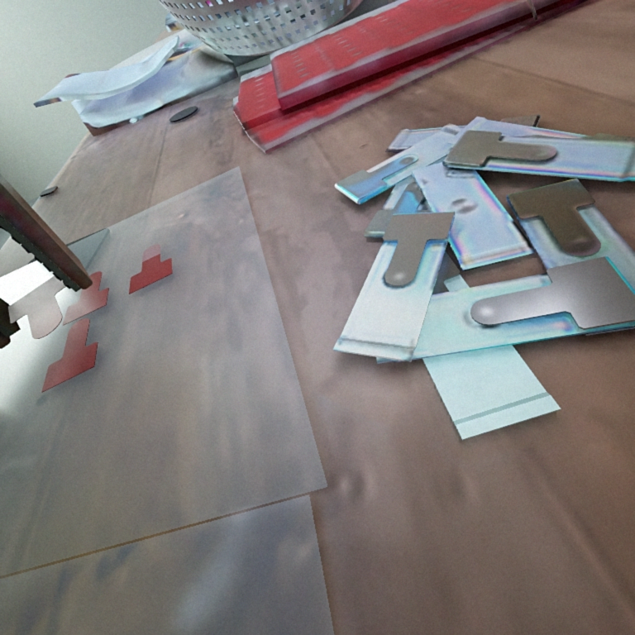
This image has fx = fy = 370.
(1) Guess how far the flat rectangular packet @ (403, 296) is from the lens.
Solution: around 112 millimetres
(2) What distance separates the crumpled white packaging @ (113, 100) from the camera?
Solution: around 456 millimetres
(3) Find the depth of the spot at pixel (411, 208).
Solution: around 147 millimetres
